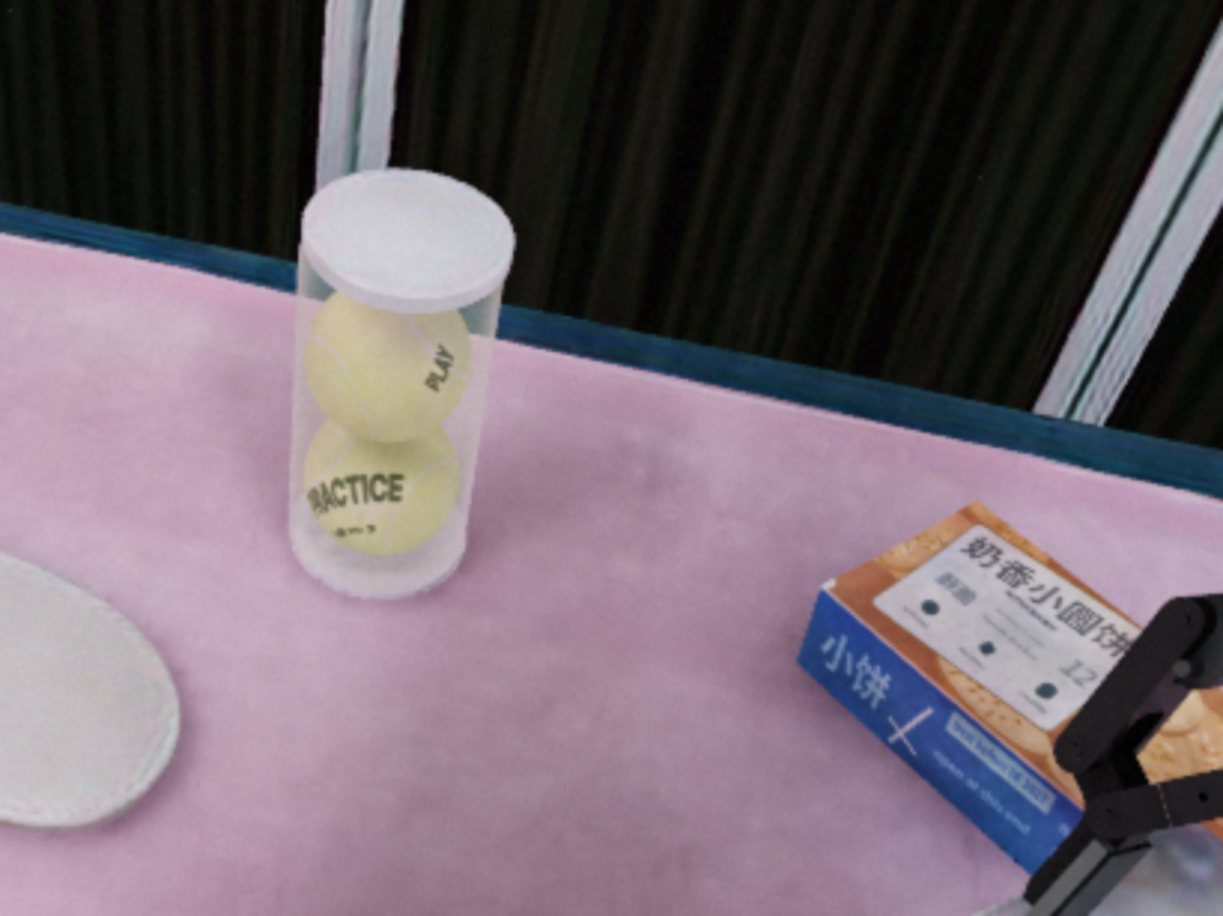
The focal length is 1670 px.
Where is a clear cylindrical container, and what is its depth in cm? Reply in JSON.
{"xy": [389, 538], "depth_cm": 67.2}
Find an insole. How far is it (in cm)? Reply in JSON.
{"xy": [37, 684], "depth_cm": 64.1}
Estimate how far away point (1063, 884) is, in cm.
45.8
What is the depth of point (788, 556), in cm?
73.9
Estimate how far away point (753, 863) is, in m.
0.628
